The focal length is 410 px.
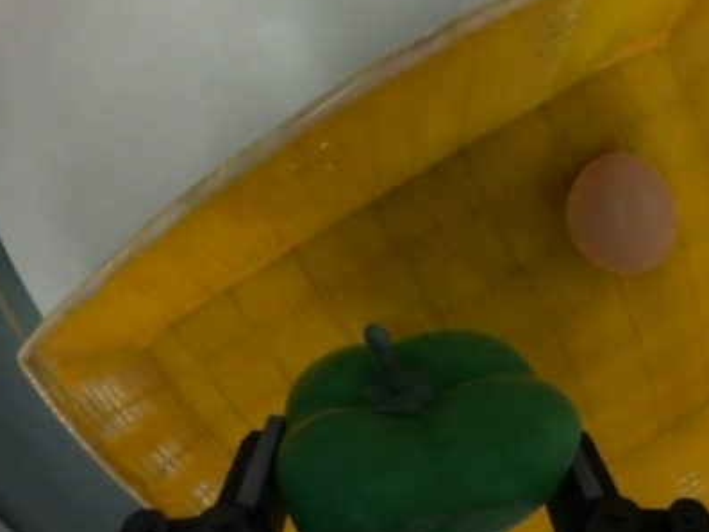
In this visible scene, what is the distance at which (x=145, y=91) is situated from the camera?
0.18 meters

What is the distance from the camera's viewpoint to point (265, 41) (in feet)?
0.56

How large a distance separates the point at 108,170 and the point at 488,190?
204 millimetres

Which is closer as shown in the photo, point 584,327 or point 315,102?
point 315,102

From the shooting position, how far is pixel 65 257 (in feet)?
0.75

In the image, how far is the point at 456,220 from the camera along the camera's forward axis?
0.591ft

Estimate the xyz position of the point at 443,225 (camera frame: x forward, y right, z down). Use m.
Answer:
(0.182, 0.040, -0.018)

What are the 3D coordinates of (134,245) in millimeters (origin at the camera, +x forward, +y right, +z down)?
(131, -77, -6)

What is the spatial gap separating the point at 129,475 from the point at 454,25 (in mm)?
269

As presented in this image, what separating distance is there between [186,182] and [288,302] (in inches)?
3.21

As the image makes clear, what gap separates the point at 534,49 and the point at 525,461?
4.92 inches

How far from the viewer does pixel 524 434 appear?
0.08 m

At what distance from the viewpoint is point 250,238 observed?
168 mm

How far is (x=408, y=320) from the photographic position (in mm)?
201

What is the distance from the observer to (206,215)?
0.14 meters

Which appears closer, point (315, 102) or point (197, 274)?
point (315, 102)

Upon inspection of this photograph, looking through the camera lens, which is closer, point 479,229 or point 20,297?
point 479,229
